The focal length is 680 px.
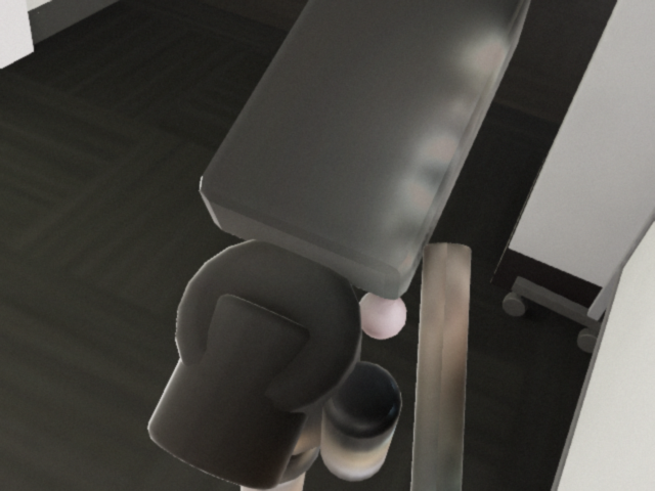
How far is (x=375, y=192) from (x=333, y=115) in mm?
22

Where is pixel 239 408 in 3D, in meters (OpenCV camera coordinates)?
(-0.018, 0.033, 0.139)

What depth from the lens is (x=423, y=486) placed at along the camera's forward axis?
13.4 centimetres

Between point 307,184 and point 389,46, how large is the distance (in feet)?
0.13

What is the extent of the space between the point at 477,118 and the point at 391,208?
0.105 feet

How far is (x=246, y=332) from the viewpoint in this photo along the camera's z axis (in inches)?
5.61

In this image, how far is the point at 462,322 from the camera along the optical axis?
0.14m

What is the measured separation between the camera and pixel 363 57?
6.20 inches

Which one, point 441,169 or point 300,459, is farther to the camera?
point 300,459

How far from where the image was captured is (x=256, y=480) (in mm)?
141

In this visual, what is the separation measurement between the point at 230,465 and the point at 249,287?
3.7cm

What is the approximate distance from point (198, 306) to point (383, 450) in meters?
0.06

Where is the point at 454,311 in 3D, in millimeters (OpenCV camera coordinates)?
(26, 13, 138)

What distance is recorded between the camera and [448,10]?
162 millimetres

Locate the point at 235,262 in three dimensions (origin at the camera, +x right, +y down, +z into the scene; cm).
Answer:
(-2.1, 0.4, 15.3)

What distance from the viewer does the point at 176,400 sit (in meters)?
0.14

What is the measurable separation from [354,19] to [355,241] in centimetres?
5.7

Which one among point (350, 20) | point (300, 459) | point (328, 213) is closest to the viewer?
point (328, 213)

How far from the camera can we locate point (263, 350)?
0.14 m

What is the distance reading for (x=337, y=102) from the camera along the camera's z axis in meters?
0.15

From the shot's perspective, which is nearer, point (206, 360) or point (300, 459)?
point (206, 360)

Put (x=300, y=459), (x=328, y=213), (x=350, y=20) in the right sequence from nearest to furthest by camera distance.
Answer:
(x=328, y=213)
(x=350, y=20)
(x=300, y=459)
